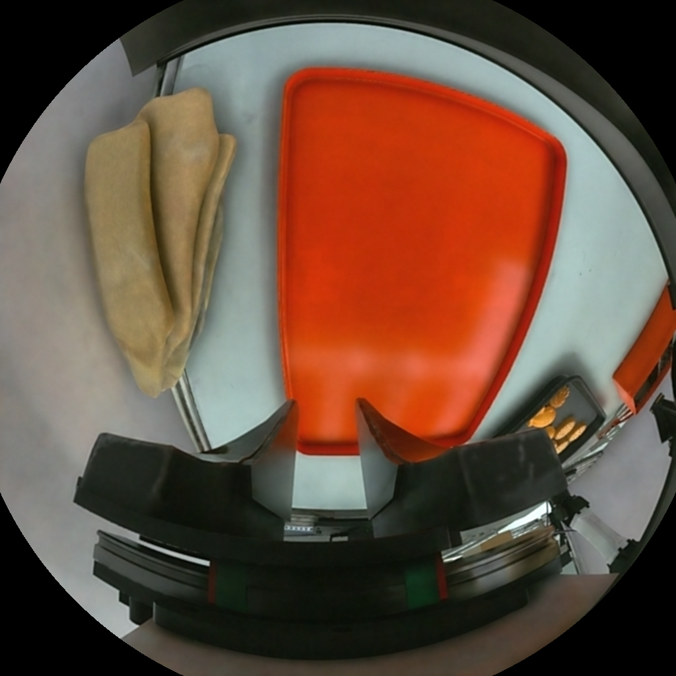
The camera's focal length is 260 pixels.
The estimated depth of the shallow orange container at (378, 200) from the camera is 6 inches.
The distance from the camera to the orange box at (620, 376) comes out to 9 inches.
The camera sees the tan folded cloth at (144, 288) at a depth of 5 inches.
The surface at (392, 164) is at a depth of 5 inches.
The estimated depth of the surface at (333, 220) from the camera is 6 inches.
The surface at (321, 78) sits 4 inches from the camera.
